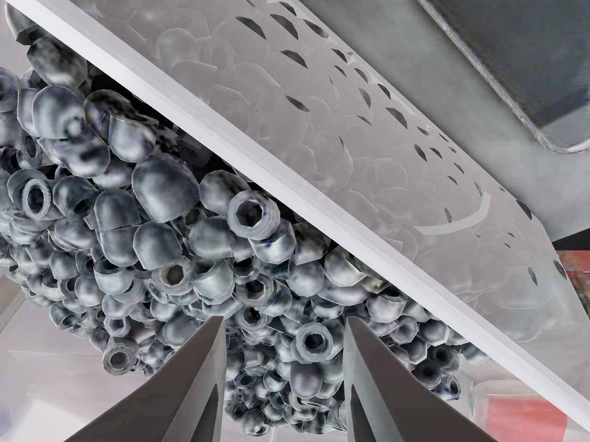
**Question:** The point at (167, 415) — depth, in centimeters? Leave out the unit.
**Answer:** 6.8

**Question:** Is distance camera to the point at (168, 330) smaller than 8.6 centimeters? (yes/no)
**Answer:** no

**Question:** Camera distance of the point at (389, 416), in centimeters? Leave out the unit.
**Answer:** 7.1

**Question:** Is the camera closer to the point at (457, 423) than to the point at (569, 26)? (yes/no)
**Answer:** yes

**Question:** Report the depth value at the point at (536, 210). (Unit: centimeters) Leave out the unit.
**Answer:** 28.1

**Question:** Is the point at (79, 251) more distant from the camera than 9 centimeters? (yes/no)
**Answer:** yes

